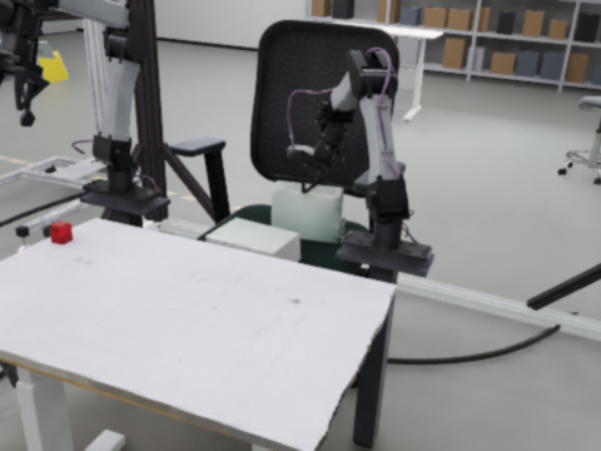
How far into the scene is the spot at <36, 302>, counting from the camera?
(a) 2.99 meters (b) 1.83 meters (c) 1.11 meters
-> c
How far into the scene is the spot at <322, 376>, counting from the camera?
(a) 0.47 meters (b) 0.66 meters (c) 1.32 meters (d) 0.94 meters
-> d
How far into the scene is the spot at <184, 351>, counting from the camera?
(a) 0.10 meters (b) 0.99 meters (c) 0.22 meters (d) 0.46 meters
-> b
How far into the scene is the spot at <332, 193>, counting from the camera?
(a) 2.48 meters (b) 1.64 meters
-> b
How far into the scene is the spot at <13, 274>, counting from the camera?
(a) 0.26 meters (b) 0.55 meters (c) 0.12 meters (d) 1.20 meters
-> d
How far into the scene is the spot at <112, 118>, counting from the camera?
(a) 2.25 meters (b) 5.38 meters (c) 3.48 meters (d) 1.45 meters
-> d
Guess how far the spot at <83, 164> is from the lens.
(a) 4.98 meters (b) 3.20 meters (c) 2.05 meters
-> b
